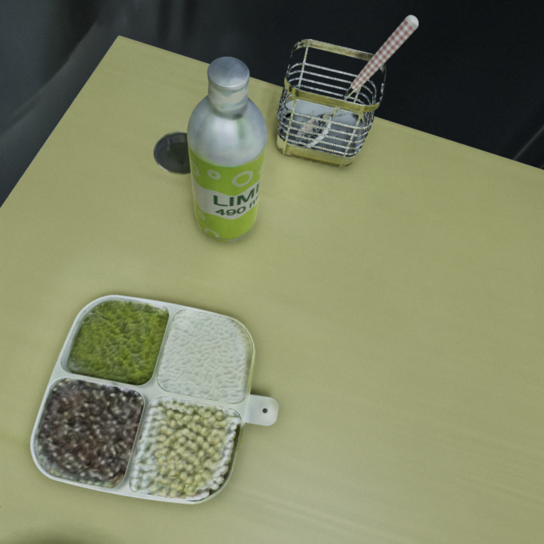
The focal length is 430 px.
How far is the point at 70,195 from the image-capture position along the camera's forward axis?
0.460 metres

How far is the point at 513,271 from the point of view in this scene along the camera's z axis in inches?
18.98

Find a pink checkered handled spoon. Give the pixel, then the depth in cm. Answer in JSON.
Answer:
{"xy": [381, 59], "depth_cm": 43.4}

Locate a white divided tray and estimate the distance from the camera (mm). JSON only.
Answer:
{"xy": [175, 406], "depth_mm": 365}

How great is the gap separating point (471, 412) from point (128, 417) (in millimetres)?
318

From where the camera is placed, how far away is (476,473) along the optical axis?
0.390 m

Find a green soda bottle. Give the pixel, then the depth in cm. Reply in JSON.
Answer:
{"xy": [228, 171], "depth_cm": 34.1}

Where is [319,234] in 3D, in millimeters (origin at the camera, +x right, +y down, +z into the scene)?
(53, -42, 474)

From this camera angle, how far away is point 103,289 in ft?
1.385

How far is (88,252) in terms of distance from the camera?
1.430ft

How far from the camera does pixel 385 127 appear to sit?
549 millimetres

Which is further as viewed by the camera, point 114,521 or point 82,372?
point 82,372

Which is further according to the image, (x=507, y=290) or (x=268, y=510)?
(x=507, y=290)

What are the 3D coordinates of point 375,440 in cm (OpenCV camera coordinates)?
(9.5, 15.5, 39.2)

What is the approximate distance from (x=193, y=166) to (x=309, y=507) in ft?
1.004

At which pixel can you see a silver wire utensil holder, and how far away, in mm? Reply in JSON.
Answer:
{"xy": [332, 155], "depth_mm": 493}

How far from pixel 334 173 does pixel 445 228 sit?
0.144 meters

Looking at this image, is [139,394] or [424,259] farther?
[424,259]

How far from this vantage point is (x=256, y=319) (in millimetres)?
427

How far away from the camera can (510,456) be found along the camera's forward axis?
0.400 metres

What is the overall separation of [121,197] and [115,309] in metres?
0.134
